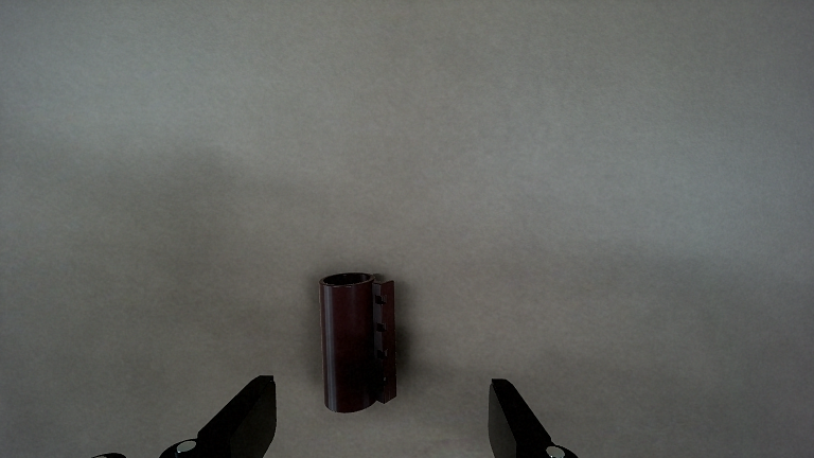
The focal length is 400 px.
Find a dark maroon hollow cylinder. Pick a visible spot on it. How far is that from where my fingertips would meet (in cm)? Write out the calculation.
Where the fingertips would meet: pixel (383, 392), depth ≈ 15.8 cm
Dark maroon hollow cylinder: pixel (350, 357), depth ≈ 18.5 cm
Ahead = object depth − fingertip depth = 18.5 − 15.8 = 2.7 cm
Right of the fingertips ≈ -1.7 cm
Down from the fingertips ≈ -0.5 cm
Total distance = √(ahead² + right² + down²) = √(2.7² + (-1.7)² + (-0.5)²) = 3.2 cm
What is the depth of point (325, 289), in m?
0.184
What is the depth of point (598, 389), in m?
0.213
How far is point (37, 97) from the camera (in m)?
0.201
